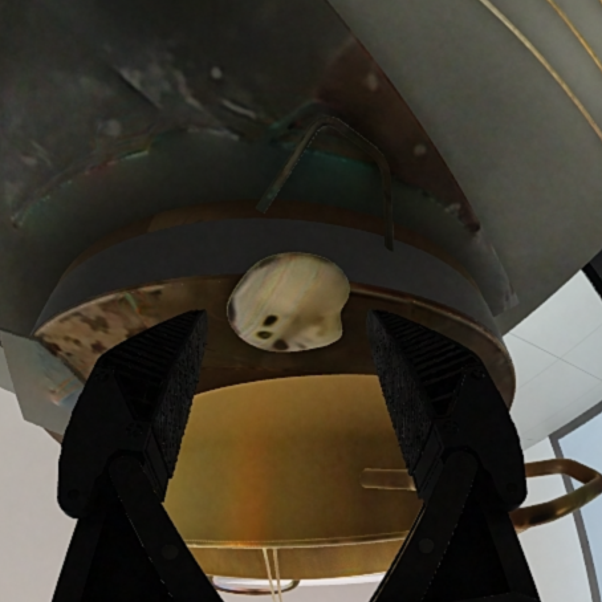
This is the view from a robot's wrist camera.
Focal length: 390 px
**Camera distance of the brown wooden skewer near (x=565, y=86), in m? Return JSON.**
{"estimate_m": 0.168}

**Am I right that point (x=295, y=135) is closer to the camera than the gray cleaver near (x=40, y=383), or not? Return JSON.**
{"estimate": true}

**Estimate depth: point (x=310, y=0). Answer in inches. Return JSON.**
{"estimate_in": 5.1}

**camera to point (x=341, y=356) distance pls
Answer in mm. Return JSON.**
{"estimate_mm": 201}

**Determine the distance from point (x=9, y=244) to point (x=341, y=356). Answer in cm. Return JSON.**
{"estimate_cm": 22.7}

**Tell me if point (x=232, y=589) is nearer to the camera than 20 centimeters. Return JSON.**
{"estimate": false}

